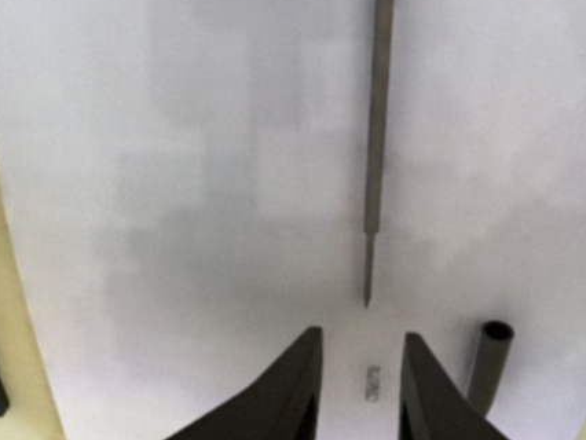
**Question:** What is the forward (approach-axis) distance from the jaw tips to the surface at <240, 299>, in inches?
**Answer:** 1.5

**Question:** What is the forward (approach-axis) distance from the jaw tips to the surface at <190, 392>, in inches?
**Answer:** 1.5

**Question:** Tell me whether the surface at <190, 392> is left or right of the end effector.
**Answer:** left

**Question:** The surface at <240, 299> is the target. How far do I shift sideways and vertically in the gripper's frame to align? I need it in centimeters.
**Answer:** 4.0 left; 1.6 down

